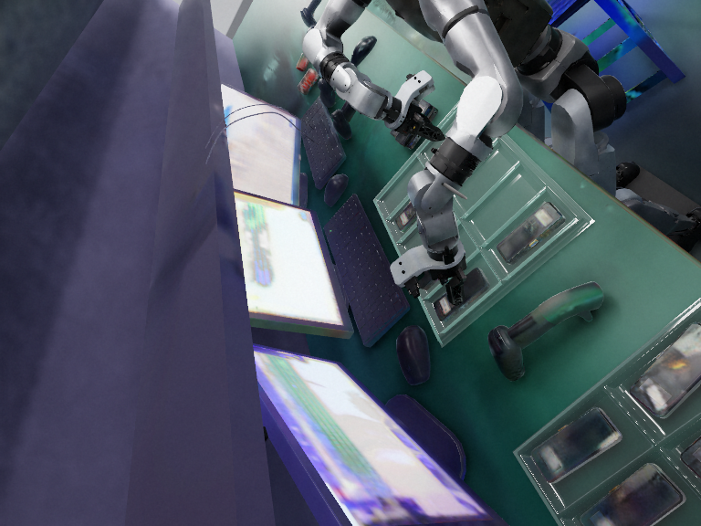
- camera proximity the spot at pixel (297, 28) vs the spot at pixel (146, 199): The spot at pixel (146, 199)
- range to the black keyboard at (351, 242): 1.13 metres
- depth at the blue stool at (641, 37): 1.28 metres
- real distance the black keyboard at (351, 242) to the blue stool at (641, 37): 1.05 metres
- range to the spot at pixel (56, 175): 1.04 metres
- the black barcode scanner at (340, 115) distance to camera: 1.31 metres
